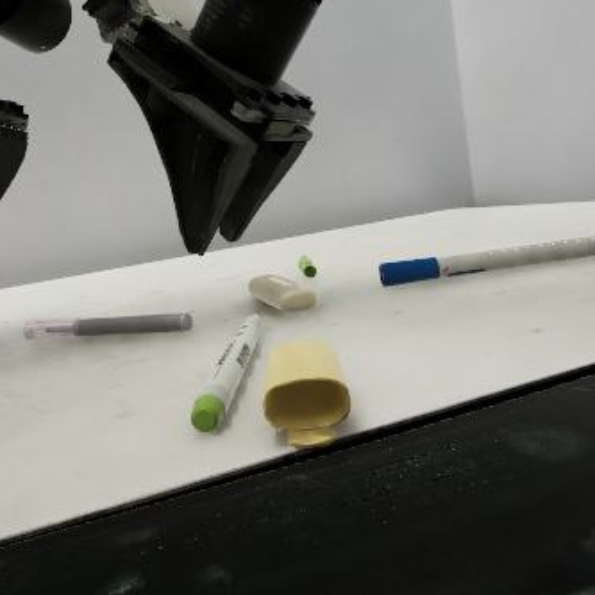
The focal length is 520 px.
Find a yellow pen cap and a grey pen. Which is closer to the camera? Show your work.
Yellow pen cap: pixel (315, 402), depth ≈ 15.5 cm
Grey pen: pixel (81, 329), depth ≈ 31.9 cm
Depths: 15.5 < 31.9
Answer: yellow pen cap
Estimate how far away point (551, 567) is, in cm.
8.5
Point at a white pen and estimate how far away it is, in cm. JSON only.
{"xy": [445, 267], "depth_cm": 32.8}
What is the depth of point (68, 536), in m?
0.114
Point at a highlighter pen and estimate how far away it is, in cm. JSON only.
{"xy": [281, 290], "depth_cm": 30.4}
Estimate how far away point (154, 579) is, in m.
0.097
